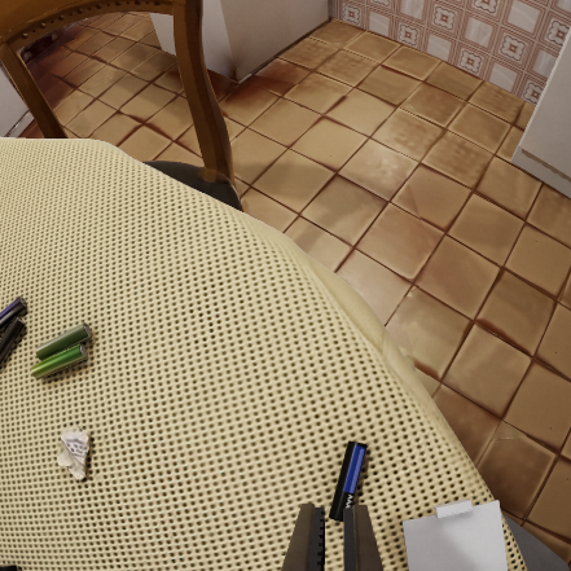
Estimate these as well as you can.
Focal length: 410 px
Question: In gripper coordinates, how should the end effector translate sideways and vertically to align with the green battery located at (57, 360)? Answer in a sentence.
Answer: The alignment correction needed for the green battery located at (57, 360) in the end effector's frame is 176 mm left and 27 mm up.

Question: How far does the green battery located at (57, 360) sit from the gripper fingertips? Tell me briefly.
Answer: 203 mm away.

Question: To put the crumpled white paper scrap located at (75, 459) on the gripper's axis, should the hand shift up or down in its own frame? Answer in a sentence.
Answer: In gripper coordinates, pointing straight at the crumpled white paper scrap located at (75, 459) requires the gripper to move down.

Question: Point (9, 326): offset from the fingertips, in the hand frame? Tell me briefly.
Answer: Should be 229 mm left, 44 mm up and 105 mm forward.

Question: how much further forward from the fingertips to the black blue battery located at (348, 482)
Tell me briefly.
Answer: Roughly 72 mm ahead of the tips.

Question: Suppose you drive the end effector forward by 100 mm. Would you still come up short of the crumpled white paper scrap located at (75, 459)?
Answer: No

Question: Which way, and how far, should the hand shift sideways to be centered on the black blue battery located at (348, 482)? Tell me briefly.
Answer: Just about 6 mm right.

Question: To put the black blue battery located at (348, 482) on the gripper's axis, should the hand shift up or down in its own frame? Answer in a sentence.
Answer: To aim directly at the black blue battery located at (348, 482), the end effector must shift, in its own frame, down.

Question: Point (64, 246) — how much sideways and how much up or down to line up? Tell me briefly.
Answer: Approximately 205 mm left and 101 mm up.

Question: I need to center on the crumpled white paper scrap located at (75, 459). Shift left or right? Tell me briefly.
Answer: My answer: left.

